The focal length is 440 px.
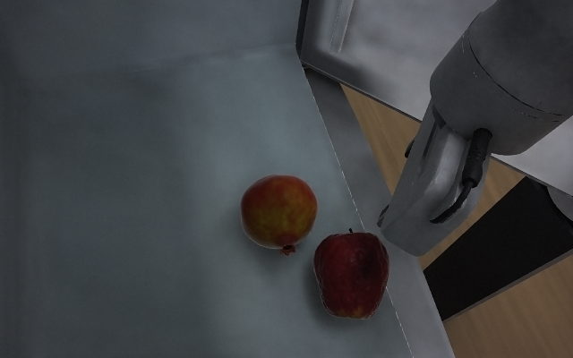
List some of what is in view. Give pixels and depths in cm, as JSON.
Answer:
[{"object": "dark red fruit", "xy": [349, 263], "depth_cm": 37.1}, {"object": "pomegranate", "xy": [280, 198], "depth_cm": 38.4}]

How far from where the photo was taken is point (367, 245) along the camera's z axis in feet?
1.24

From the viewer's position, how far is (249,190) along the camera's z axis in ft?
1.32

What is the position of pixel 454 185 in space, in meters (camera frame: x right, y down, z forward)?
(0.105, 0.004, 0.273)

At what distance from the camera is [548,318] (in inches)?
59.87

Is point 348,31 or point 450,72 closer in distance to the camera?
point 450,72

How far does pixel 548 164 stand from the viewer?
1.705 feet

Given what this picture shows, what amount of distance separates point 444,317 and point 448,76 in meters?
1.09

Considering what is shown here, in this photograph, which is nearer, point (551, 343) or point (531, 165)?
point (531, 165)

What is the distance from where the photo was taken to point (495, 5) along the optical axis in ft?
0.88

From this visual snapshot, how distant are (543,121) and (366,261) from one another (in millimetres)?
173

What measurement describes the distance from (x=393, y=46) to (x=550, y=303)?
1444 millimetres

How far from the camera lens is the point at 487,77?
266mm

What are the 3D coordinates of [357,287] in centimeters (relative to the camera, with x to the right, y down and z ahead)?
(6.0, 9.2, 36.9)

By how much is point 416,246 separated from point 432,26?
0.27m

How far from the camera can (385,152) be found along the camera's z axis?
1820 mm

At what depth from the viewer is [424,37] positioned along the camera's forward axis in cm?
47.7

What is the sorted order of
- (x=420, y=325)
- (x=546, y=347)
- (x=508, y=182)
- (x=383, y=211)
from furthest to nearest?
(x=508, y=182) → (x=546, y=347) → (x=420, y=325) → (x=383, y=211)
